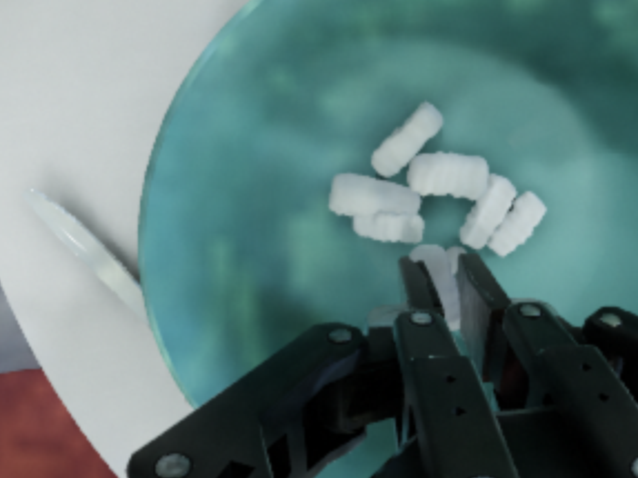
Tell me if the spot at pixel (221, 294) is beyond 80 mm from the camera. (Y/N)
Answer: Y
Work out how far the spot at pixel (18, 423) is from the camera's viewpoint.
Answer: Close to 399 mm.
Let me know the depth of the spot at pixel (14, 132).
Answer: Looks like 194 mm.
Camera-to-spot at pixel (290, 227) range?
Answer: Around 196 mm.
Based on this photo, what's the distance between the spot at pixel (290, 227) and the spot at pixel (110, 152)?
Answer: Around 72 mm, point to point.
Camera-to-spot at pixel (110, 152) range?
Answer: Its depth is about 196 mm.
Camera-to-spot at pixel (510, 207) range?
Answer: The depth is 197 mm.
